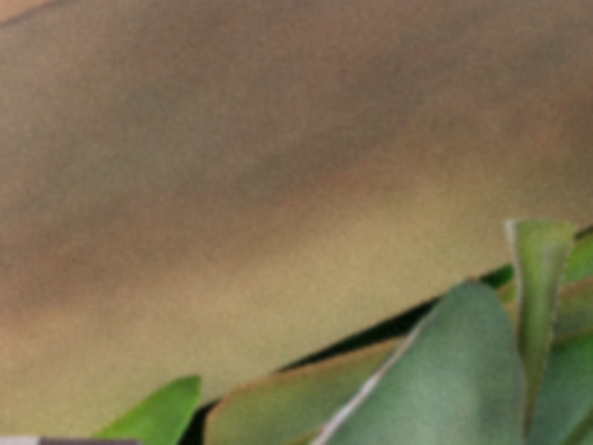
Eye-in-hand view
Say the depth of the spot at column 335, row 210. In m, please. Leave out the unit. 0.239
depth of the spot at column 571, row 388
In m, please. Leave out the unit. 0.212
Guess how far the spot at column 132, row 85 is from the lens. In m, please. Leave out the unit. 0.196
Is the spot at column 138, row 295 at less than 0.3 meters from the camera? yep
